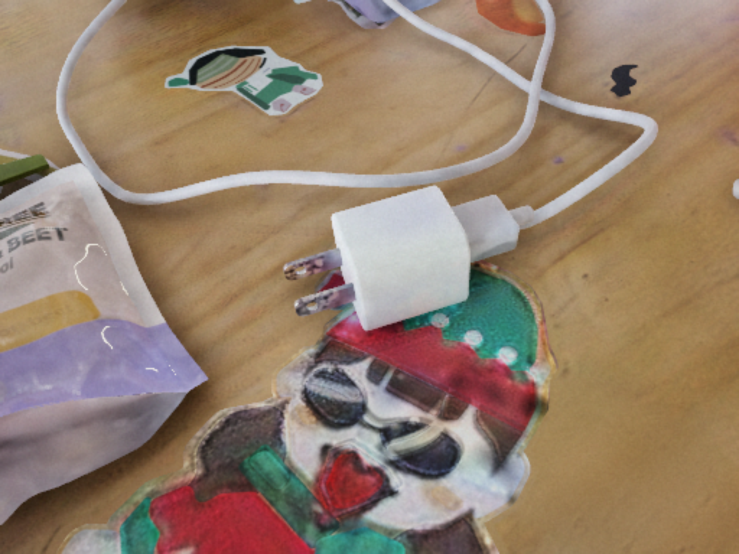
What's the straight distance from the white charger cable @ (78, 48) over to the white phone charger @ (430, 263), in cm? 16.9 cm.
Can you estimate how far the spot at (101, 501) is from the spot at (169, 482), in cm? 1.6 cm.
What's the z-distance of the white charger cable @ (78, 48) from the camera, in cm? 23.5 cm.
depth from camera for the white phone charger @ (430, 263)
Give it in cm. 15.3 cm.
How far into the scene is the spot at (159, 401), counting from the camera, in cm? 14.8 cm.
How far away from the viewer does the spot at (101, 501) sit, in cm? 14.6 cm.
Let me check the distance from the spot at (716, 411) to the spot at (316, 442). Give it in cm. 9.3 cm.
